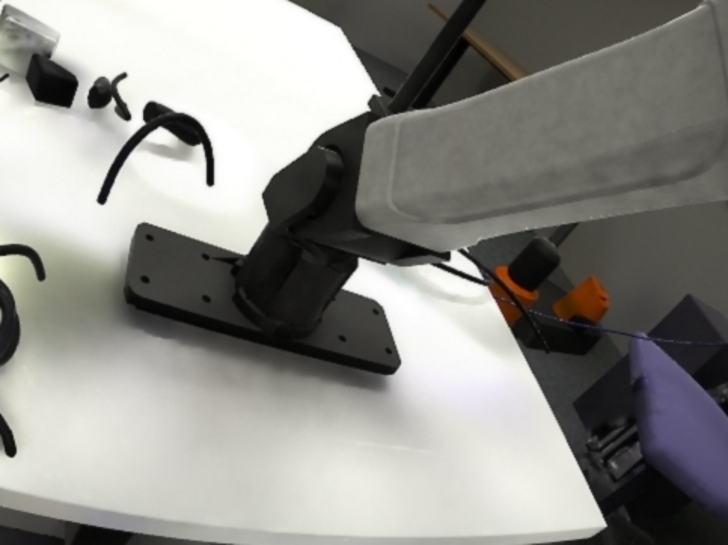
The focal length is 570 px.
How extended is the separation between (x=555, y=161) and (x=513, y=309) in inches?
57.76

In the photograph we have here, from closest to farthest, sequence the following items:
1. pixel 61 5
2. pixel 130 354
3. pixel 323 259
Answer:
pixel 130 354, pixel 323 259, pixel 61 5

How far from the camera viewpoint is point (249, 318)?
1.146 feet

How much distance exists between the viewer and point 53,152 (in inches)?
14.76

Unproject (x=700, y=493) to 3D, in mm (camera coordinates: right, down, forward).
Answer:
(750, 505, 1072)

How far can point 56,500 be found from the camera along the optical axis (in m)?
0.21

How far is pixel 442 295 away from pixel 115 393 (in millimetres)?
357

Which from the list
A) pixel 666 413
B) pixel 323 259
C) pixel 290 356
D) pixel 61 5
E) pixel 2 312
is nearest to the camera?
pixel 2 312

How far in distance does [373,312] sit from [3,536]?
0.64 metres

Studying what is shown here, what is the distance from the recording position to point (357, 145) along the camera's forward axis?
0.910 ft

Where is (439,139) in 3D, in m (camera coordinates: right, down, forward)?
(0.033, -0.057, 0.241)

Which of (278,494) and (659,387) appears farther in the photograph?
(659,387)

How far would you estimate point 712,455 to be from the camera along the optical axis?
118.5 centimetres

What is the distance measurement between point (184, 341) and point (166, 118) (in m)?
0.13

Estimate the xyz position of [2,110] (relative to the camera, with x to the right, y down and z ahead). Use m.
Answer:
(-0.280, -0.121, 0.369)

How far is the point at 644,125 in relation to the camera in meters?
0.16

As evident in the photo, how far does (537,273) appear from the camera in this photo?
61.23 inches

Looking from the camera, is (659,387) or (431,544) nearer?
(431,544)

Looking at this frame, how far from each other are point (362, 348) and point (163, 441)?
164 mm

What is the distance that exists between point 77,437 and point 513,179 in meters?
0.23

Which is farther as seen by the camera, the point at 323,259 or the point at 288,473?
the point at 323,259

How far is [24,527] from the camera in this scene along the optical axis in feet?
2.17

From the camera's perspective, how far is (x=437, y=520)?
33.8 centimetres
